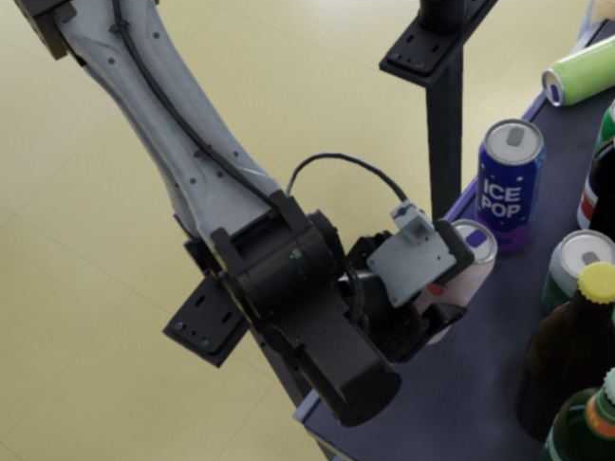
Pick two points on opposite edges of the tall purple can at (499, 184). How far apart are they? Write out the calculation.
True span ~ 6.3 cm
Edge pixels: (477, 183), (540, 187)
Span in pixels = sqrt((540 - 477)**2 + (187 - 183)**2) = 63 px
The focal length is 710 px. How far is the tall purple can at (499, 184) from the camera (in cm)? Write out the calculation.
Depth = focal length * true span / span in pixels = 710 * 6.3 / 63 = 71.0 cm
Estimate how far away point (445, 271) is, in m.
0.58
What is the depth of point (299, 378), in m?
1.06
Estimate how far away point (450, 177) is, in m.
1.26
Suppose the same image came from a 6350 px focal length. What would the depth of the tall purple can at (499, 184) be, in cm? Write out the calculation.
Depth = focal length * true span / span in pixels = 6350 * 6.3 / 63 = 635.0 cm
